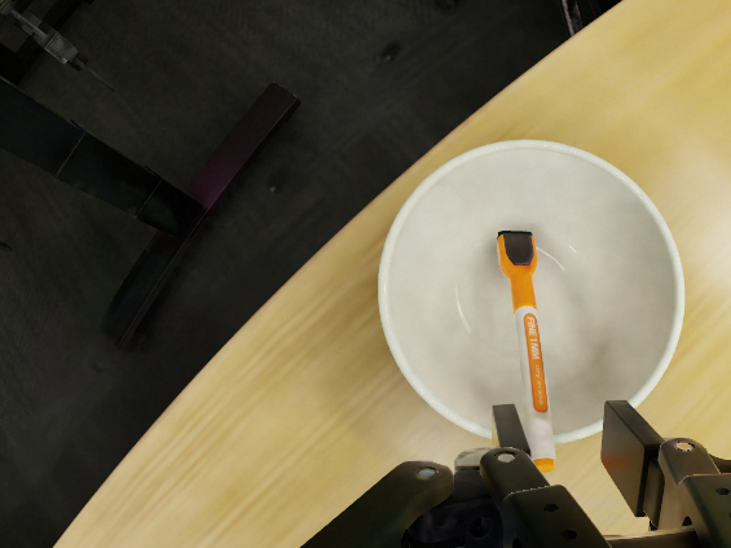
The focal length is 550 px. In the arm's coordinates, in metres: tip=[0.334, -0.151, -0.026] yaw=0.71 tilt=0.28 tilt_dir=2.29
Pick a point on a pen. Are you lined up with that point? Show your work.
Pen: pixel (536, 406)
Spot straight below the gripper: (540, 419)
Error right in the image: about -0.001 m
Error up in the image: about 0.005 m
Image right, in the arm's axes = (cos(yaw), sin(yaw)) = (cos(0.71), sin(0.71)) = (0.758, 0.652)
Image up, in the arm's axes = (-sin(yaw), cos(yaw)) = (-0.652, 0.758)
Move = error right * image right + error up * image up = -0.001 * (0.758, 0.652) + 0.005 * (-0.652, 0.758) = (-0.004, 0.003) m
Goal = tip + move = (0.334, -0.151) + (-0.004, 0.003) = (0.330, -0.148) m
Distance to move = sqrt((-0.004)^2 + 0.003^2) = 0.005 m
Lined up (within 0.02 m)? 0.005 < 0.02, so yes
